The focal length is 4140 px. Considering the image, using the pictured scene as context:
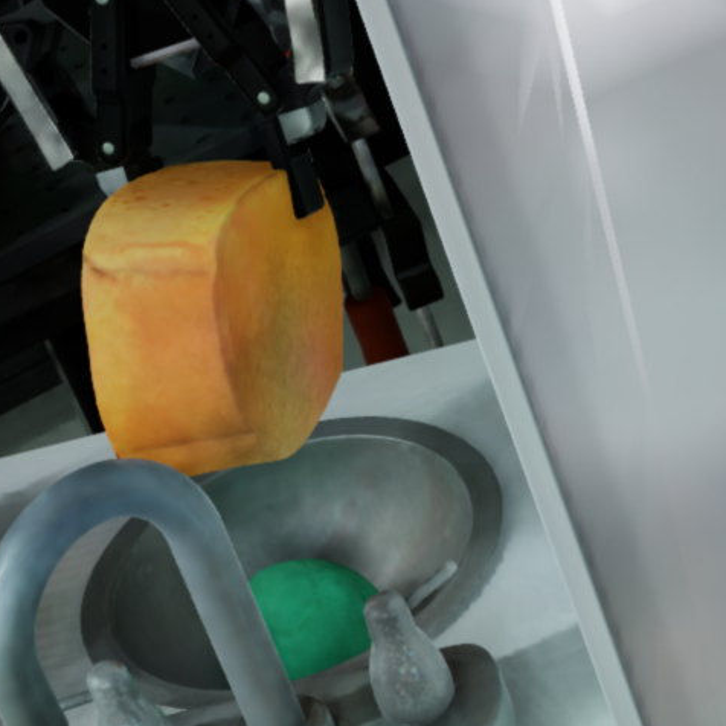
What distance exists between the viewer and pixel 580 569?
1.317 m

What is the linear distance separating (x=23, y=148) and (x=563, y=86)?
3.050 feet

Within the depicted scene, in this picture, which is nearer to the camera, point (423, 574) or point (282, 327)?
point (282, 327)

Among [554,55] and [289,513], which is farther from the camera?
[289,513]

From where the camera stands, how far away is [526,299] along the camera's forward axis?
1.262 m

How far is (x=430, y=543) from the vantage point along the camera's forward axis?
5.243ft

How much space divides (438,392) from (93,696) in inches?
9.58

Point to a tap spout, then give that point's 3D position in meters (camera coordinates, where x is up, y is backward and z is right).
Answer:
(16, 670), at (-0.100, -1.345, -0.113)

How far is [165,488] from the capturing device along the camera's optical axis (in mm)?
1366

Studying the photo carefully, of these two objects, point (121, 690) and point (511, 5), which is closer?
point (511, 5)

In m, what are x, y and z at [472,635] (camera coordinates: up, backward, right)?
(-0.098, -1.488, 0.039)

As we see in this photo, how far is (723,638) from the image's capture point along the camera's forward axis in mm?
1342

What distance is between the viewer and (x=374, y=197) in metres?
2.035

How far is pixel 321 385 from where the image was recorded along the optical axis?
1.509m

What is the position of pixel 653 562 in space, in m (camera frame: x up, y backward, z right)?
(-0.064, -1.323, 0.093)

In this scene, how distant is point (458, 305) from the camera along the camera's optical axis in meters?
3.244

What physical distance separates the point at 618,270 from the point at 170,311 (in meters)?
0.221

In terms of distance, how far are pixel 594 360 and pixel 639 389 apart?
18 mm
